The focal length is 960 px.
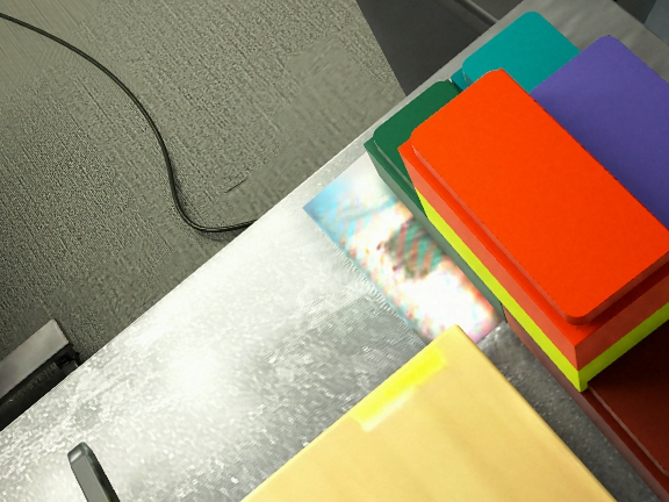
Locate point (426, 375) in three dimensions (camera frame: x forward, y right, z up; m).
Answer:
(0.776, 0.074, -0.100)

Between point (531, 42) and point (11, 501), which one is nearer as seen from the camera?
point (531, 42)

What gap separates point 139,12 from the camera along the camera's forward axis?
86.53 inches

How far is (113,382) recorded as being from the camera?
902 mm

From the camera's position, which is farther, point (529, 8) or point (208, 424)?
point (529, 8)

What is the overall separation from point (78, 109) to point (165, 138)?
24.5 centimetres

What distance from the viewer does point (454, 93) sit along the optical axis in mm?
823

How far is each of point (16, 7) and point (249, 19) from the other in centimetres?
62.3

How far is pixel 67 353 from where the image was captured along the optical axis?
6.068 feet

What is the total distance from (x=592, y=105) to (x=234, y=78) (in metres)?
1.431

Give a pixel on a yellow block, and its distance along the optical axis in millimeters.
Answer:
(582, 377), 688 millimeters

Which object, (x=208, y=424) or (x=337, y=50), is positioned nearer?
(x=208, y=424)

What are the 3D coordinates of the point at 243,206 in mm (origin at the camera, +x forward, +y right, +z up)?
(1942, -185, 91)

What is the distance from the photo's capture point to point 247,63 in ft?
6.779

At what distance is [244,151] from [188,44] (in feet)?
1.048

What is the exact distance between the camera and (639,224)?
60.8 centimetres

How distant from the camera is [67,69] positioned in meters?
2.194

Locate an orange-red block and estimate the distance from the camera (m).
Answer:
[566, 203], 0.625 m

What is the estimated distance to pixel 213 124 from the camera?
2.033 metres
